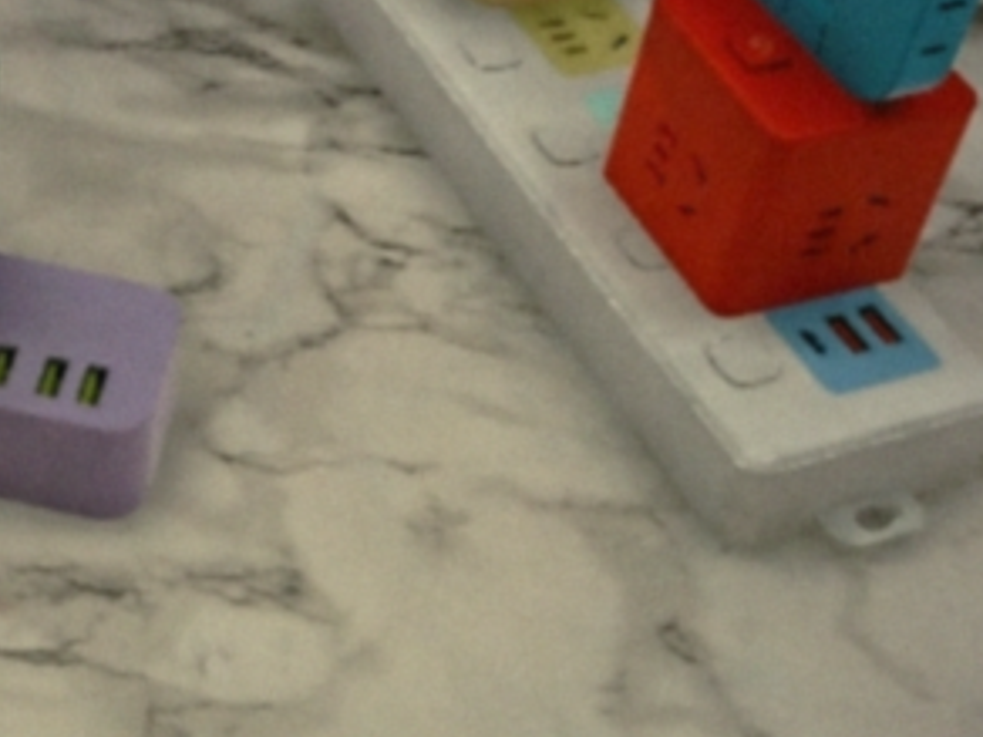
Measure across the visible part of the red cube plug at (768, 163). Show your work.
Real size ≈ 7.9 cm
Endpoints: (623, 102), (922, 228)
Apparent size = √((922 − 623)² + (228 − 102)²) = 324 px
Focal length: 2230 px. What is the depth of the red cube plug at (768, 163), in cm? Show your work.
Depth = focal length × real size / apparent size = 2230 × 7.9 / 324 = 54.4 cm
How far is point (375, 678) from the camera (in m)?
0.491
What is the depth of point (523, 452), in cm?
54.7
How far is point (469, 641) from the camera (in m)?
0.501
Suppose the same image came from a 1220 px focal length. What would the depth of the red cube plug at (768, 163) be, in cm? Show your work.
Depth = focal length × real size / apparent size = 1220 × 7.9 / 324 = 29.7 cm
